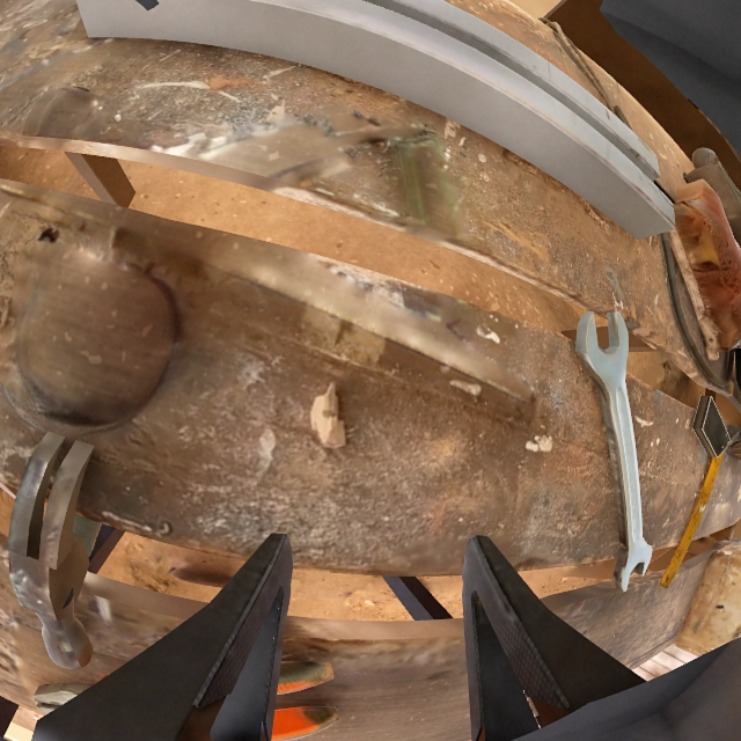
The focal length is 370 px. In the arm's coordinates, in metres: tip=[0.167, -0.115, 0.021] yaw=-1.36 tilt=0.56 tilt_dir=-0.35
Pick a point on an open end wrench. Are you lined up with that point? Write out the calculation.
Open end wrench: pixel (604, 378)
Spot straight below the gripper: (327, 481)
Error right in the image ≈ 0.177 m
Error up in the image ≈ 0.051 m
Image right, in the arm's axes = (cos(yaw), sin(yaw)) = (cos(-1.36), sin(-1.36)) = (0.209, -0.978)
Image up, in the arm's axes = (-sin(yaw), cos(yaw)) = (0.978, 0.209)
Move = error right · image right + error up · image up = 0.177 · (0.209, -0.978) + 0.051 · (0.978, 0.209) = (0.087, -0.162) m
New position = tip + move = (0.167, -0.115) + (0.087, -0.162) = (0.254, -0.277) m
Length of the move = √(0.087² + (-0.162)²) = 0.184 m
Lined up (within 0.02 m)? 0.184 ≥ 0.02, so no
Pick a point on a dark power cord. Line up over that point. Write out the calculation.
Dark power cord: pixel (674, 288)
Spot straight below the gripper: (327, 481)
Error right in the image ≈ 0.304 m
Error up in the image ≈ 0.135 m
Image right, in the arm's axes = (cos(yaw), sin(yaw)) = (cos(-1.36), sin(-1.36)) = (0.209, -0.978)
Image up, in the arm's axes = (-sin(yaw), cos(yaw)) = (0.978, 0.209)
Move = error right · image right + error up · image up = 0.304 · (0.209, -0.978) + 0.135 · (0.978, 0.209) = (0.196, -0.269) m
New position = tip + move = (0.167, -0.115) + (0.196, -0.269) = (0.363, -0.384) m
Length of the move = √(0.196² + (-0.269)²) = 0.333 m
Already lined up (within 0.02 m)? 0.333 ≥ 0.02, so no
